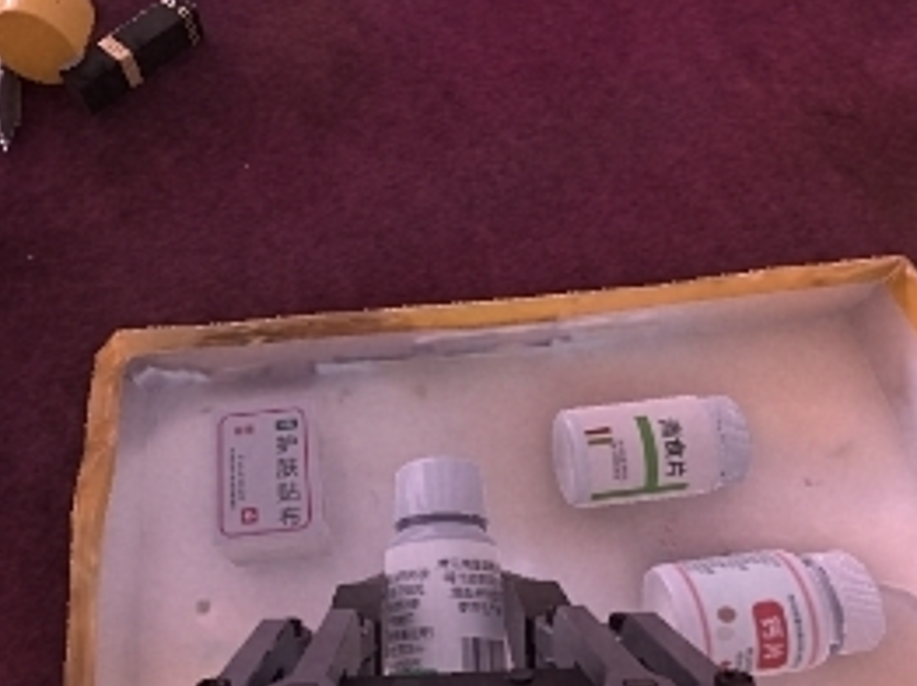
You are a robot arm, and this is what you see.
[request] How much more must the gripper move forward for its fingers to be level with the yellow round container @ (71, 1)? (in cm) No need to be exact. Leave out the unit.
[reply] 12
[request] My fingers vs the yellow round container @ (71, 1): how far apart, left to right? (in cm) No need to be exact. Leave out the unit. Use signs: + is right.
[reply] -17
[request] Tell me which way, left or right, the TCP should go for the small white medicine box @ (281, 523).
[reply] left
